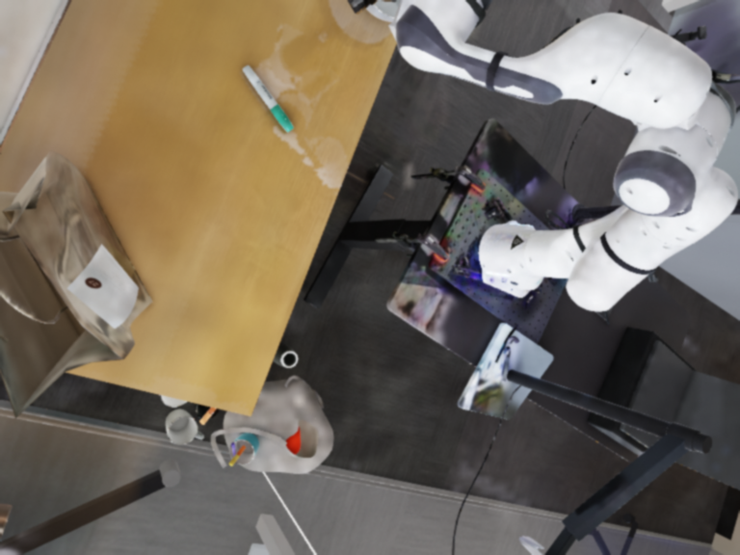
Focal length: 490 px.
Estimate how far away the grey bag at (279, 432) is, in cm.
170.1
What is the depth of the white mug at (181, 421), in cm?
168.0
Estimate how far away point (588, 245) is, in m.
1.01
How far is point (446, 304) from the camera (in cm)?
128.0
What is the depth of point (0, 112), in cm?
72.3
